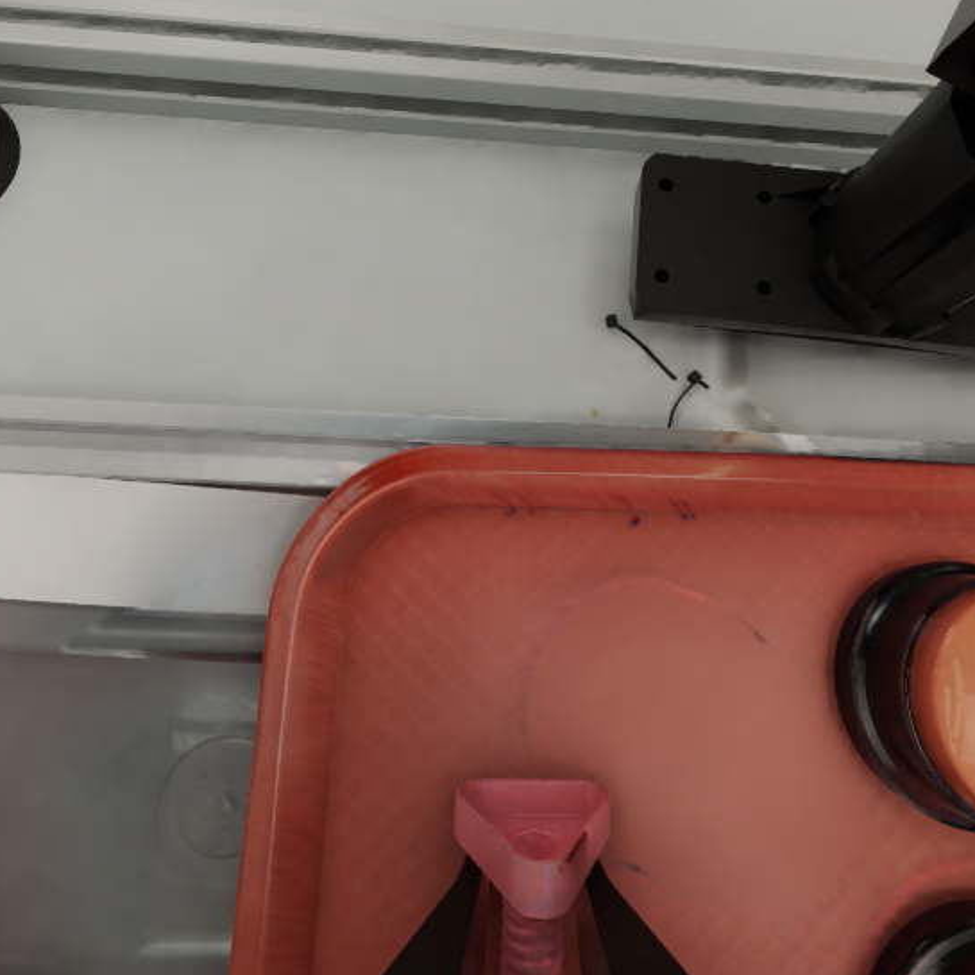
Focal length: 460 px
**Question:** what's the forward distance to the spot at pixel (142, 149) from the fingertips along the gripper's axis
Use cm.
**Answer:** 3.9 cm

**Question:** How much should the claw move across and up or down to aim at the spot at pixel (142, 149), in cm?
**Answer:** 18.7 cm left, then 28.7 cm up

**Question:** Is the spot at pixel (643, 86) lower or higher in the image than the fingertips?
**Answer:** Higher

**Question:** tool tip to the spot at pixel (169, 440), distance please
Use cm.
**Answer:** 19.7 cm

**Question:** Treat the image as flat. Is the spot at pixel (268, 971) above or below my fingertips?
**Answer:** Below

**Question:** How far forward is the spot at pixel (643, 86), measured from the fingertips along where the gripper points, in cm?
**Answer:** 2.1 cm

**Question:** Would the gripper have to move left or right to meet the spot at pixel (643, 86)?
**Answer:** Right

